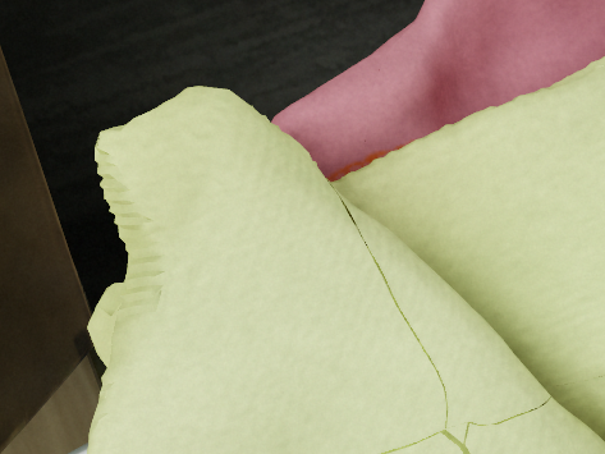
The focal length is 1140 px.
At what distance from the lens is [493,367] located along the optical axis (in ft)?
0.536

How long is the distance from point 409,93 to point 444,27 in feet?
0.058

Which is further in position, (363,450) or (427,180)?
(427,180)

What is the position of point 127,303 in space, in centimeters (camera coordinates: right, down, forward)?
(-2.6, 1.1, 16.9)

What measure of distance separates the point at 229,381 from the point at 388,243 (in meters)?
0.029

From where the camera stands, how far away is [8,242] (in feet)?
1.602

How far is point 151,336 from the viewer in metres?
0.158

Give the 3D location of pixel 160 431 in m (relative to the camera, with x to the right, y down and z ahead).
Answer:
(-0.020, 0.028, 0.160)

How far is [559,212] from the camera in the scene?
181 mm

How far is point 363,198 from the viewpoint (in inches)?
7.29

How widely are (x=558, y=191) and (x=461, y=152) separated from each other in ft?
0.055

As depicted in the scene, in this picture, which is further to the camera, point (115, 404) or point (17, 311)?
point (17, 311)

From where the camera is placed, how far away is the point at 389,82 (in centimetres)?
19.9

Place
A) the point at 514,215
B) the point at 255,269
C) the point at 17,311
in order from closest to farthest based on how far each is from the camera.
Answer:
the point at 255,269 → the point at 514,215 → the point at 17,311

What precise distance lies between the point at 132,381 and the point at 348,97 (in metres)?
0.065

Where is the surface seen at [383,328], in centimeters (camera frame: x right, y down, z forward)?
(1.1, 1.4, 15.9)

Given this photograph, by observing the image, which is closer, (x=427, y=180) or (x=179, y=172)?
(x=179, y=172)

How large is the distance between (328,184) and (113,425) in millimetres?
45

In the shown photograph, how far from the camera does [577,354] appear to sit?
6.97 inches

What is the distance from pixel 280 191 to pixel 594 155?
5.7 centimetres

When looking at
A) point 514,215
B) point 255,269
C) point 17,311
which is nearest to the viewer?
point 255,269

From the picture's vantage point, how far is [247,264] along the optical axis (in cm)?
15.3

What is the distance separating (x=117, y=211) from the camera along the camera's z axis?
0.173 metres
